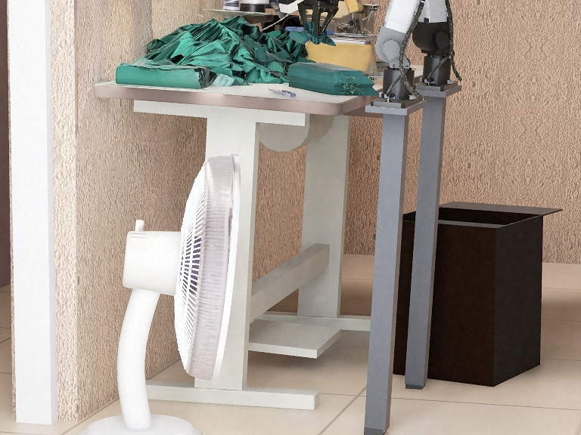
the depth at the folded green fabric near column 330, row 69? 3.74 metres.
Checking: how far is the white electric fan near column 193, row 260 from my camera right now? 3.39 metres.
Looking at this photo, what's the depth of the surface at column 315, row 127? 4.44 metres.
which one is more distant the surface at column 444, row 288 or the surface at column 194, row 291 The surface at column 444, row 288.
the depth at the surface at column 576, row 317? 4.90 metres.
